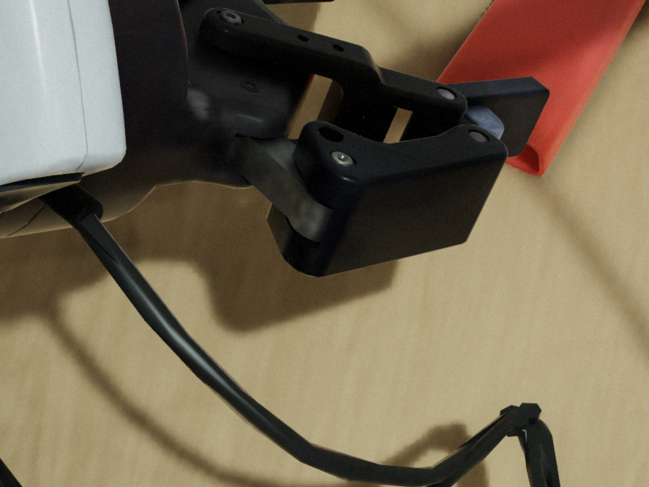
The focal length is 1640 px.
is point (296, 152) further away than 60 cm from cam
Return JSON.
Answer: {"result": false}
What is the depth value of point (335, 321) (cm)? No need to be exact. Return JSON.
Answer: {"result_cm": 49}
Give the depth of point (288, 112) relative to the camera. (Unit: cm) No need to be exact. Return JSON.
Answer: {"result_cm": 37}
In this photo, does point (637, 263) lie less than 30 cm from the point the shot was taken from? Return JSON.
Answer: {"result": false}
